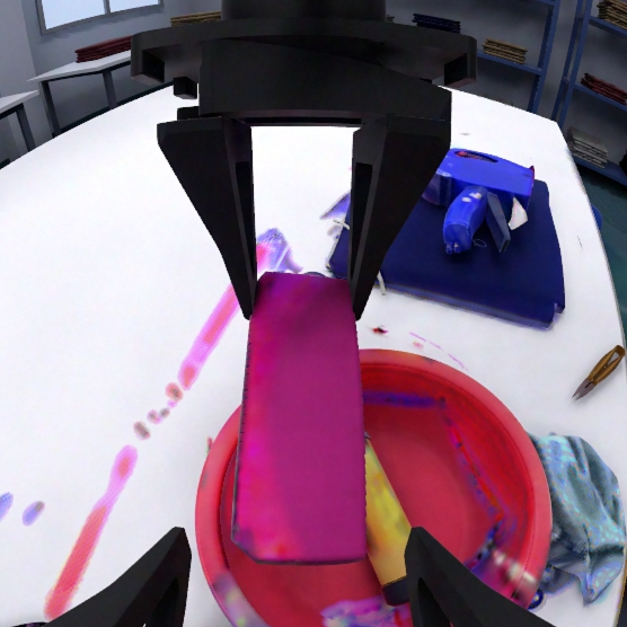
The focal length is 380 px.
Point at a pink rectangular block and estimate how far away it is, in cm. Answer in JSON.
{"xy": [277, 486], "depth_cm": 9.7}
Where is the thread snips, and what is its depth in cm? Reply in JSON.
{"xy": [597, 373], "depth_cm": 25.8}
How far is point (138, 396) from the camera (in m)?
0.261
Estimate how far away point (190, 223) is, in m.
0.411
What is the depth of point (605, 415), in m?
0.241
